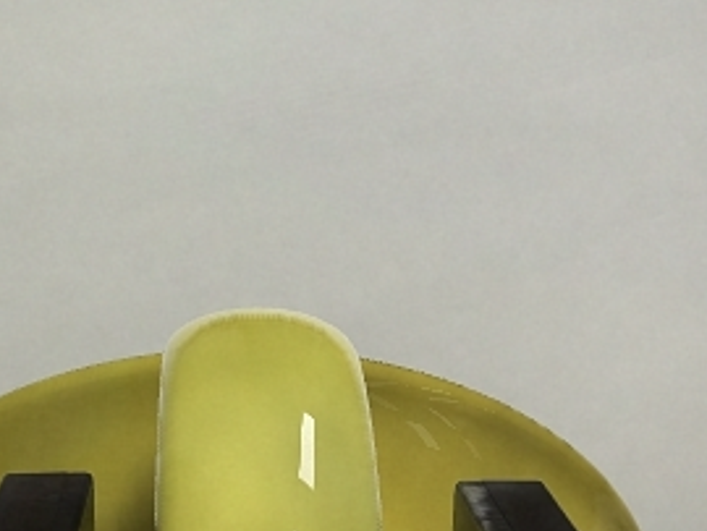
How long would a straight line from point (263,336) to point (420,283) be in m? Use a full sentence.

The 3D distance between point (263,336) and point (420,283) comes to 0.198 meters.

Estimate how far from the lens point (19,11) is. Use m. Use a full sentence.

The depth of point (19,11) is 0.387 meters.

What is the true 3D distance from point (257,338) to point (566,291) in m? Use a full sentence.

The straight-line distance between point (257,338) and point (566,291) is 0.204 meters.

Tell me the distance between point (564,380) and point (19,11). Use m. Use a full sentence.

Taking depth into account, point (564,380) and point (19,11) are 0.175 meters apart.

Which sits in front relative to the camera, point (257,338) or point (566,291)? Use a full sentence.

Point (257,338) and point (566,291) differ in depth, and the closer of them is point (257,338).

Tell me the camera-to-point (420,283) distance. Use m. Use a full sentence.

The camera is separated from point (420,283) by 0.317 meters.

